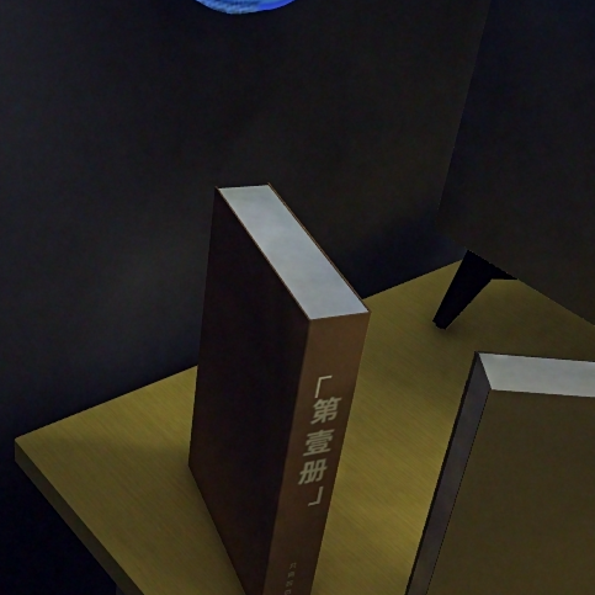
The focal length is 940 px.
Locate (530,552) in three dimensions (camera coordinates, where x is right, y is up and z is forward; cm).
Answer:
(14.5, -15.9, 58.5)

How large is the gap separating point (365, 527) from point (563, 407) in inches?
11.76

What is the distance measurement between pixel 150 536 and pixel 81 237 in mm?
249

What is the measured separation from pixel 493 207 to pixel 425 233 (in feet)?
1.197

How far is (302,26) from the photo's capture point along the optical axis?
84.1cm

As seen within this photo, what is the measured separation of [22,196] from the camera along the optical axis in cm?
71.0

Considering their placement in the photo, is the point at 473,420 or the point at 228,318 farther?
the point at 228,318

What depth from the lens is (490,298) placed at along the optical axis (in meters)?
1.102

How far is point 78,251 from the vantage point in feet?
2.572

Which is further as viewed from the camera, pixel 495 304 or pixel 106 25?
pixel 495 304

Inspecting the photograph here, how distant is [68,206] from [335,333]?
300 millimetres

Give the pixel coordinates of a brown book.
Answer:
(295, 362)

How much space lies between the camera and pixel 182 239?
870 millimetres

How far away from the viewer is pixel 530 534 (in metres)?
0.576

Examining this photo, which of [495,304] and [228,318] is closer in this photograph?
[228,318]

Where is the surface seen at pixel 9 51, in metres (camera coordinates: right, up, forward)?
(-0.194, 0.166, 0.631)

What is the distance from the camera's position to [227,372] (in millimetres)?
681

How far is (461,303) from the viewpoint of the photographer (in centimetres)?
100.3
